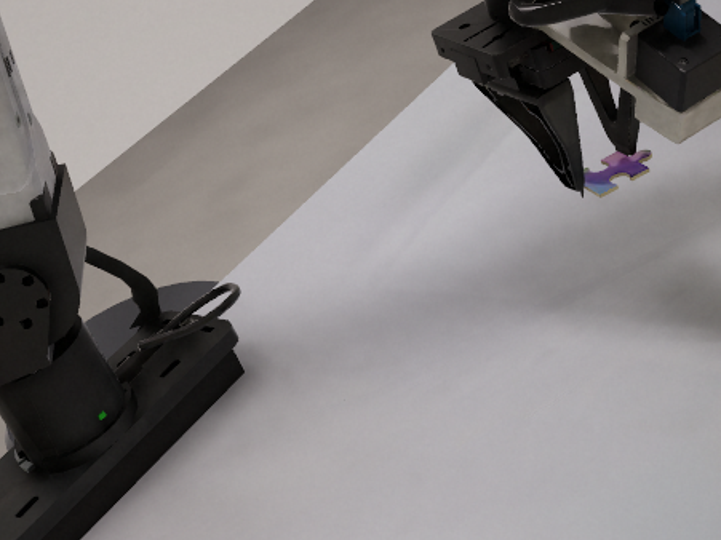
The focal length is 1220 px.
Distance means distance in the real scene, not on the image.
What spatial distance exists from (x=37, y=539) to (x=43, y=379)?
0.080 m

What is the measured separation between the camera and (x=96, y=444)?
0.630 meters

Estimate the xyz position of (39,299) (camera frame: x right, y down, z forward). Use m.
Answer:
(-0.154, 0.014, 0.581)

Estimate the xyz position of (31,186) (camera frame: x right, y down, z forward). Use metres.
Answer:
(-0.152, -0.039, 0.559)

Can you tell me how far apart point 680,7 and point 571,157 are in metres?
0.127

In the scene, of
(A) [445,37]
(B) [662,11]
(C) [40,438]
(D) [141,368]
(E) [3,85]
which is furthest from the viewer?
(D) [141,368]

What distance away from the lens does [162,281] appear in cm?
251.9

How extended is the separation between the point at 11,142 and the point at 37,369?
114 millimetres

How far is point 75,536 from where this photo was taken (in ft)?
2.055

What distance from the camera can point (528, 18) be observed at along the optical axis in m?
0.527

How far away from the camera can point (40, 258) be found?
57.1cm

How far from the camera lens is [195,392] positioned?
678mm

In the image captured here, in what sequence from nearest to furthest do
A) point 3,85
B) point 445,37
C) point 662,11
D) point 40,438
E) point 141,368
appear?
point 662,11 < point 3,85 < point 445,37 < point 40,438 < point 141,368

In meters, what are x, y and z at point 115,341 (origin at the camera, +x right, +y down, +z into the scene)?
(-0.280, 0.081, 1.393)

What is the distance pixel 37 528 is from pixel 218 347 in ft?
0.464

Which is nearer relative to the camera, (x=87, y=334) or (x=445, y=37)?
(x=445, y=37)

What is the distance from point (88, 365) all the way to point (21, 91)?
0.480ft

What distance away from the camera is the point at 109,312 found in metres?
1.458

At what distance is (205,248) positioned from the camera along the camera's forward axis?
2.574 m

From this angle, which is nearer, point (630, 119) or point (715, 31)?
point (715, 31)

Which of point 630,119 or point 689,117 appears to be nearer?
point 689,117

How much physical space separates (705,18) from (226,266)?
2.013 m

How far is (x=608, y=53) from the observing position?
1.750ft
